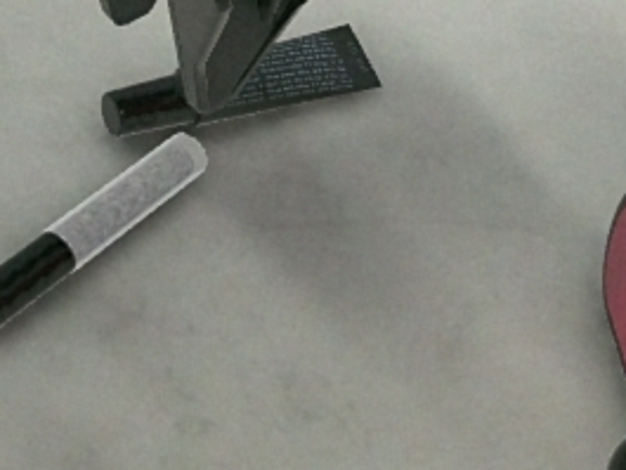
Compute the norm of the vector from the spot at pixel (x=464, y=107) to the spot at pixel (x=459, y=423). [cm] Roughly is fine.
Answer: About 13 cm.
Compute the norm of the vector from the spot at pixel (x=400, y=15) to the spot at pixel (x=447, y=72). [cm] Roughly is fine.
Answer: About 3 cm.
Compute the norm of the vector from the spot at pixel (x=480, y=88) to the spot at pixel (x=598, y=371). [cm] Roughly is fine.
Answer: About 12 cm.
Compute the depth of the spot at pixel (x=459, y=423) in camera coordinates. [cm] Roughly is fine.
Answer: About 41 cm.
So how far away from us is the spot at pixel (x=400, y=15) in this picture, in cm? Roughly is fine.
Answer: About 52 cm.
Please report the distance between the lens and the spot at pixel (x=464, y=107). [cm] Roughly is fine.
Answer: About 50 cm.
Depth reading at the spot at pixel (x=447, y=72), in cm? Roughly is fine.
Answer: About 51 cm.
